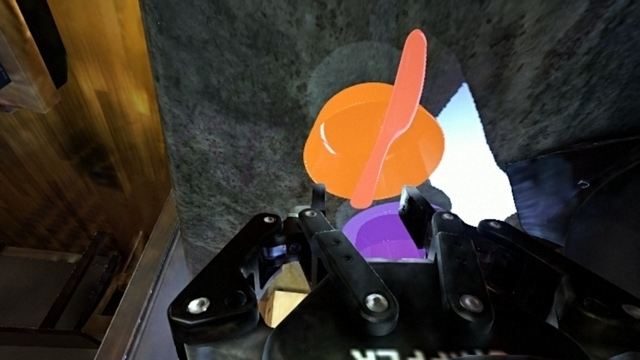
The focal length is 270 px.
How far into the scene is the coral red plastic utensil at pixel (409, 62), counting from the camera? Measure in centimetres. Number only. 16.3
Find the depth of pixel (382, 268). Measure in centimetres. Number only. 9.2
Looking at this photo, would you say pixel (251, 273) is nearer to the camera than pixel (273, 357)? No.
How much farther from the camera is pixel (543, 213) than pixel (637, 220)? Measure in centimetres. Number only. 11.5
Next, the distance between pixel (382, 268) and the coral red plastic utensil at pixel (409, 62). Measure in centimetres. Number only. 12.9
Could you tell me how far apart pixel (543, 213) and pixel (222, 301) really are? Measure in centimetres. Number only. 45.6
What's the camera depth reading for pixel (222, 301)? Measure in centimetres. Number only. 7.5
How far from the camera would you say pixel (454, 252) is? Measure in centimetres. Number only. 9.1
